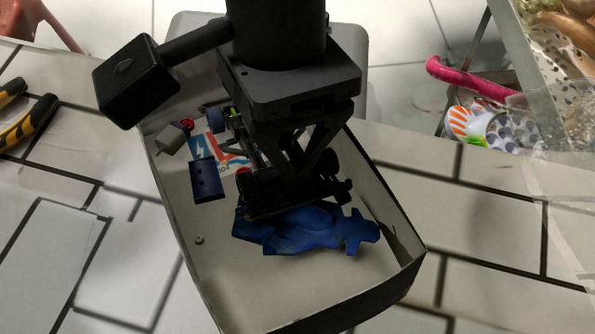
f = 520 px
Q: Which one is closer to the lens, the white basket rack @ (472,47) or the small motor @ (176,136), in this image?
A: small motor
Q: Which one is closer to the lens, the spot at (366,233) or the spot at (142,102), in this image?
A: spot at (142,102)
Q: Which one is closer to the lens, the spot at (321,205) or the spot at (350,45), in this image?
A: spot at (321,205)
